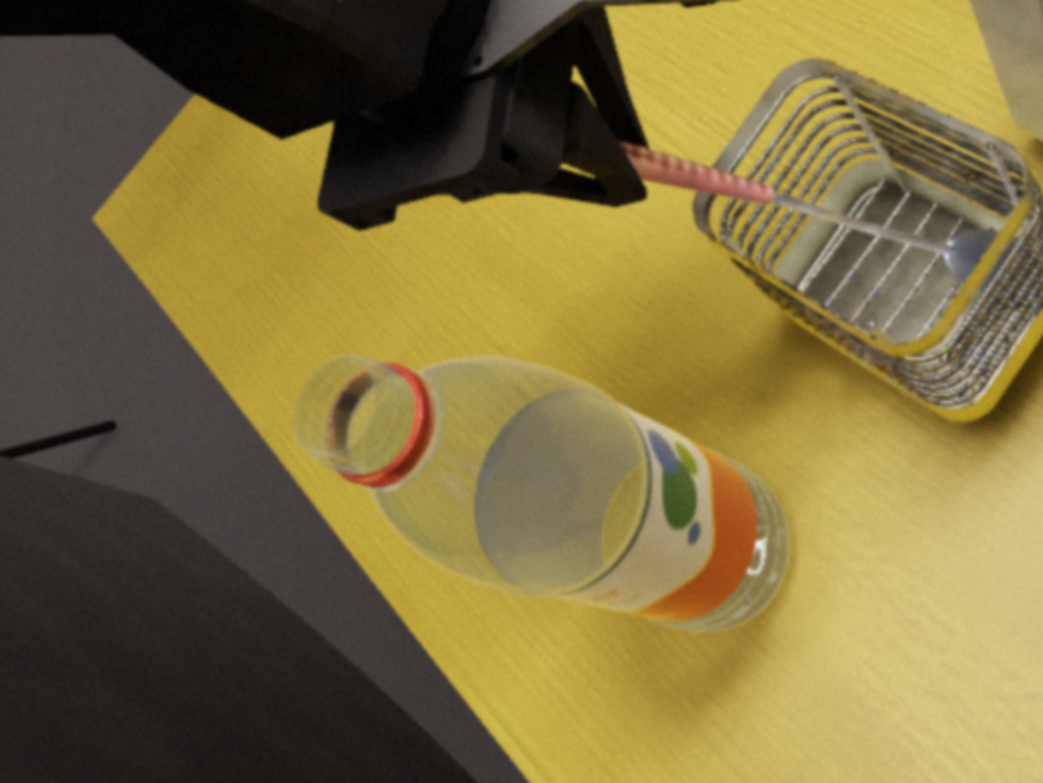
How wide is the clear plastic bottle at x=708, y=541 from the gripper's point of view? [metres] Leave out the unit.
0.063
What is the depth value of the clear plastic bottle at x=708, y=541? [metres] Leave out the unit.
0.380
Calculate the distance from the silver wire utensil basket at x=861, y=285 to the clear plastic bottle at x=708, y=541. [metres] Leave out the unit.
0.140
